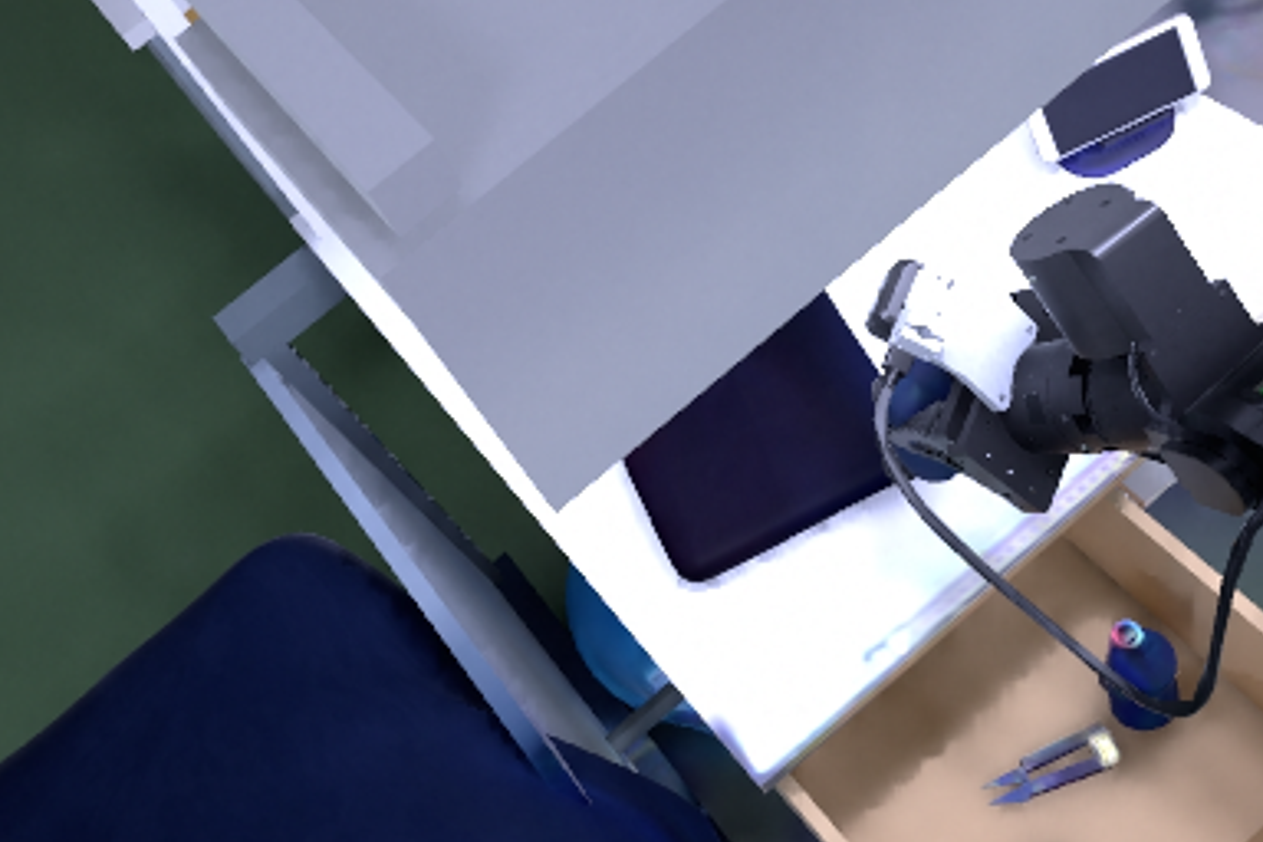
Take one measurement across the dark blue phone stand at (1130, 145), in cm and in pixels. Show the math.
True size: about 7.6 cm
Edge pixels: (1071, 174), (1173, 125)
Apparent size = sqrt((1173 - 1071)^2 + (174 - 125)^2) = 113 px
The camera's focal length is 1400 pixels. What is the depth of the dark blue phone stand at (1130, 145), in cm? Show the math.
Depth = focal length * true size / apparent size = 1400 * 7.6 / 113 = 94.2 cm
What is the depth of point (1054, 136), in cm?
95.0
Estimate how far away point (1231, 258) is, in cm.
90.8
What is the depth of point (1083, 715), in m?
0.966
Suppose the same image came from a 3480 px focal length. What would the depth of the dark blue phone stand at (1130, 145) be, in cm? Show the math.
Depth = focal length * true size / apparent size = 3480 * 7.6 / 113 = 234.1 cm
